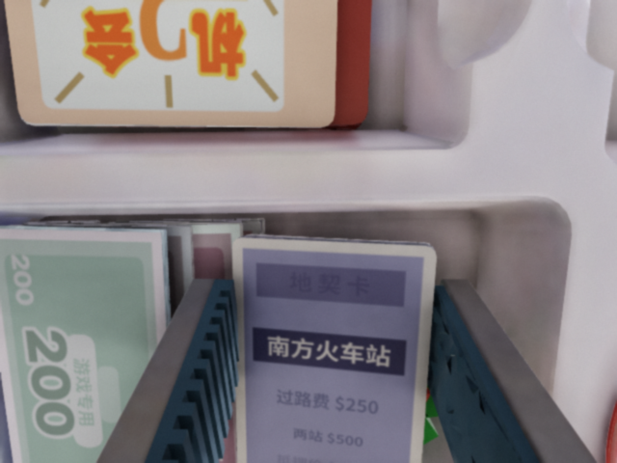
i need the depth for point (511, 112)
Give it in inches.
2.8
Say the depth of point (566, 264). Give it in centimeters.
7.6
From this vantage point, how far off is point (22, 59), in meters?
0.079
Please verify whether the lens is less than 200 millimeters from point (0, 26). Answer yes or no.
yes
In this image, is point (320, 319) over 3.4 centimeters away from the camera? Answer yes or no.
yes
